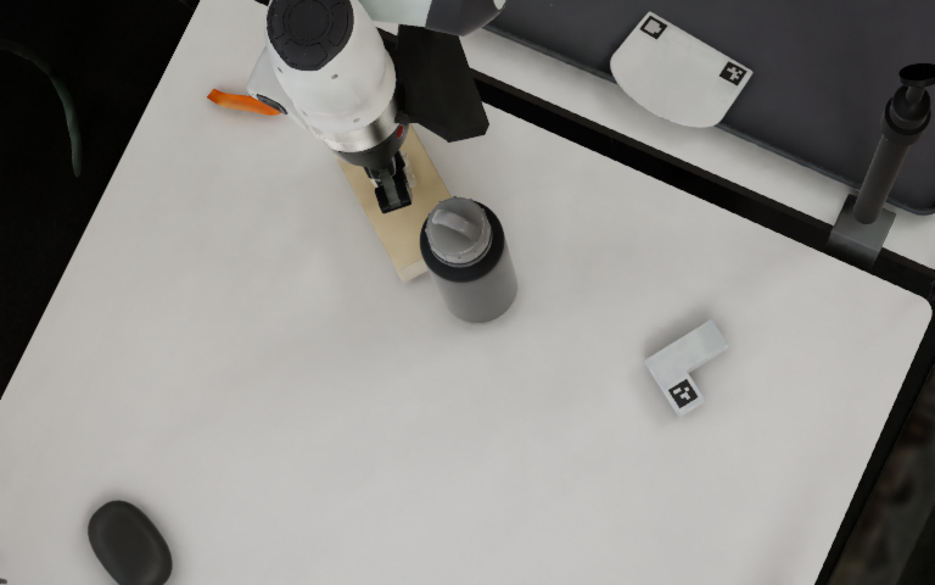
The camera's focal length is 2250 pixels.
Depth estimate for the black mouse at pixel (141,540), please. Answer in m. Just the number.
2.05
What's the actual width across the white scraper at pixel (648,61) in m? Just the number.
0.12
